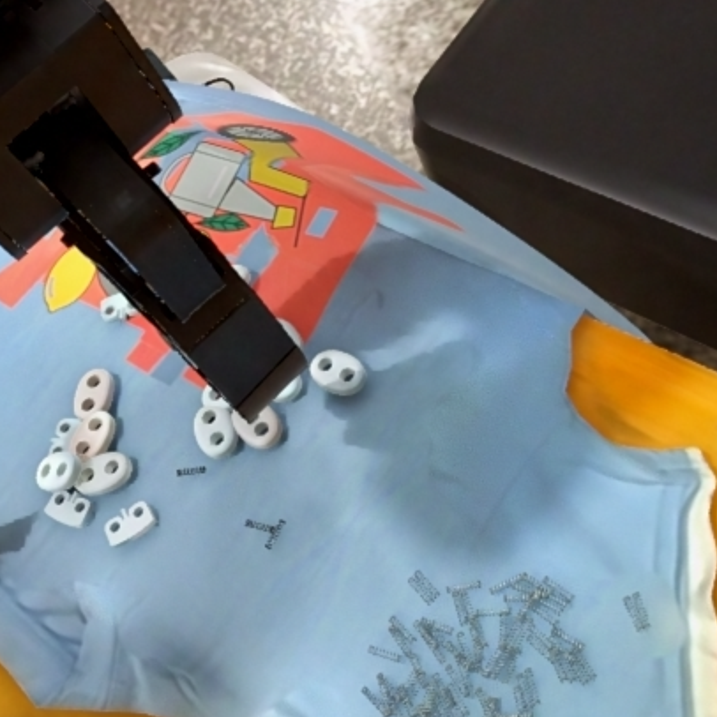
Between point (78, 430) and point (558, 548), the one closer to the camera is point (558, 548).
The depth of point (228, 521) is 0.39 m.
Going straight from point (78, 430) to point (424, 309) covers 0.14 m.
